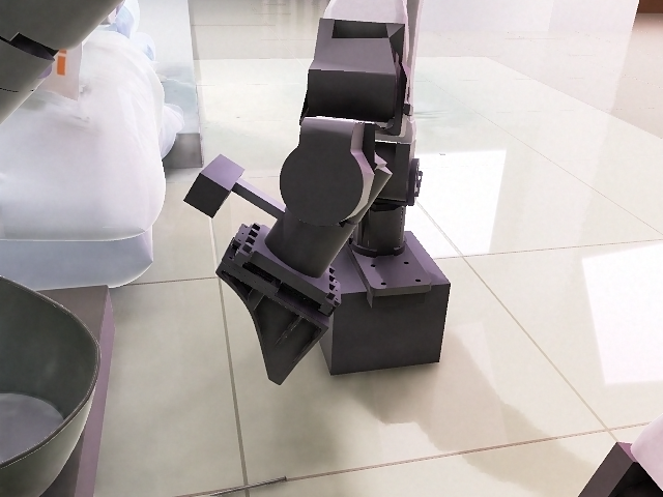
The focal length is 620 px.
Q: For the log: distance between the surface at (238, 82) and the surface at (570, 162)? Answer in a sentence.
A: Measured point to point, the surface at (238, 82) and the surface at (570, 162) are 1.093 metres apart.
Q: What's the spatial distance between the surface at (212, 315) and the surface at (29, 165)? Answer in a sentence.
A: Measured point to point, the surface at (212, 315) and the surface at (29, 165) are 0.298 metres apart.
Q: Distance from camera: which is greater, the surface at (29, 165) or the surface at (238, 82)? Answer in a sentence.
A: For the surface at (29, 165) versus the surface at (238, 82), the deeper object is the surface at (238, 82).
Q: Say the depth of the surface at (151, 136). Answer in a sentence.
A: In camera coordinates, the surface at (151, 136) has a depth of 0.866 metres.
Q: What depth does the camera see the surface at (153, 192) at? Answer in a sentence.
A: The camera is separated from the surface at (153, 192) by 0.794 metres.
